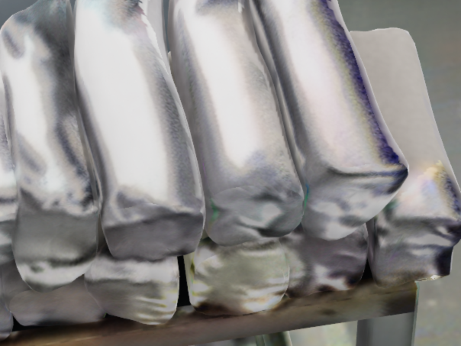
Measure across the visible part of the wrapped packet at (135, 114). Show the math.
Physical size ≈ 7.0 cm
Edge pixels: (81, 126), (182, 105)
Size in the image = sqrt((182 - 81)^2 + (126 - 105)^2) = 103 px
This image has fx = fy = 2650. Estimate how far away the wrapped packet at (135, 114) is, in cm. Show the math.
Depth = focal length * physical size / size in the image = 2650 * 7.0 / 103 = 180.1 cm
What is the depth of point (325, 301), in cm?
187.1
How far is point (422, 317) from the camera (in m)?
2.747
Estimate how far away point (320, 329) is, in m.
2.743
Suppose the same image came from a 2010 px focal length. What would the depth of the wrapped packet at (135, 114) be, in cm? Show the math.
Depth = focal length * physical size / size in the image = 2010 * 7.0 / 103 = 136.6 cm
